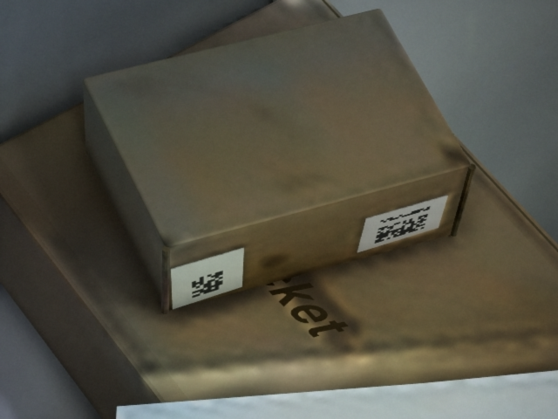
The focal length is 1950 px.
Give the range difference of the surface at (519,134) relative to the small brown box at (229,195).
The surface at (519,134) sits deeper in the scene than the small brown box at (229,195), by 54.2 centimetres.
From this vantage point, how far off is the surface at (183,234)?
From the lens, the surface at (183,234) is about 74.2 centimetres away.
distance camera the surface at (43,54)
The camera's distance to the surface at (43,54) comes out to 80.6 centimetres.
How much is the distance from the small brown box at (229,195) to the surface at (498,367)?
Going straight from the small brown box at (229,195) to the surface at (498,367) covers 12.8 centimetres.
